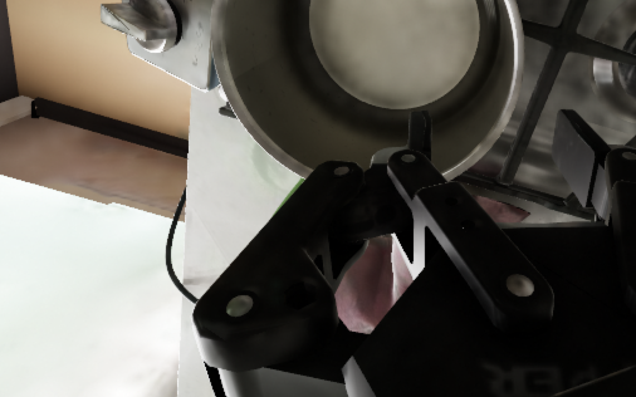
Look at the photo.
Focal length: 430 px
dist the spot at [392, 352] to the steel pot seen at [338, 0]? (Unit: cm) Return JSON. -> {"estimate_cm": 28.5}
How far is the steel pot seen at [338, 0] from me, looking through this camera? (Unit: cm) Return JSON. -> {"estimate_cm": 30.2}
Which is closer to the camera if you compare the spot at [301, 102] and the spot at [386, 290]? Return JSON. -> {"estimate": "spot at [301, 102]"}
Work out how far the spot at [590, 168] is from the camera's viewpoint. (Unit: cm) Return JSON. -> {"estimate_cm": 11.9}
